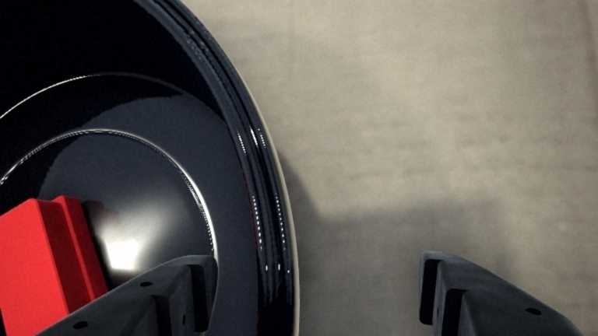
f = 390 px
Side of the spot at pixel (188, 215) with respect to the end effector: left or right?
Left, no doubt.
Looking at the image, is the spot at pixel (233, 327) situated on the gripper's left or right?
Easy: left.
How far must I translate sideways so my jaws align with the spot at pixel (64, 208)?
Best guess: 64 mm to the left.
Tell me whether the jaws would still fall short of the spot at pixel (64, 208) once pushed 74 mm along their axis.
Nope.
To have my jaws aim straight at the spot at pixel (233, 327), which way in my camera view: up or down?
The gripper should go down.
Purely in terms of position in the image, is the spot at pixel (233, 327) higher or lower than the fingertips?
In the image, the spot at pixel (233, 327) appears lower than the fingertips.
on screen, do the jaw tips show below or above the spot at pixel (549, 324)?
The jaw tips appear above the spot at pixel (549, 324) in the photo.
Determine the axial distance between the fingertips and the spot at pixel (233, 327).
Around 21 mm to go.
